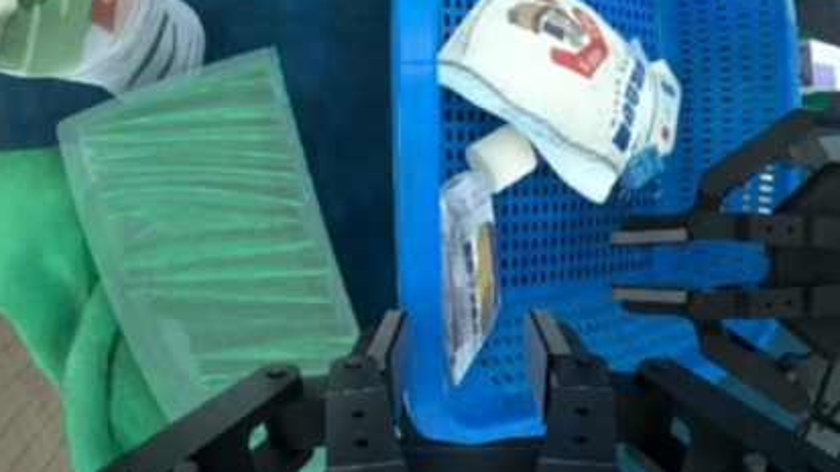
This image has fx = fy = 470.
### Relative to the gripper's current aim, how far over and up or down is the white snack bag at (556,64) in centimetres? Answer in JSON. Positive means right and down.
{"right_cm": 4.8, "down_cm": -10.7}

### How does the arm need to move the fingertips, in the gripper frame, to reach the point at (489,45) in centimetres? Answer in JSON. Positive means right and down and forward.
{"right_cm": 1.2, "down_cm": -11.6, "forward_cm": 11.1}

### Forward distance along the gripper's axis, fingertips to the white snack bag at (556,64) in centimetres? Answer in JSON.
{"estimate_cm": 11.1}

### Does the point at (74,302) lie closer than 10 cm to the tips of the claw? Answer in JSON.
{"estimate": false}

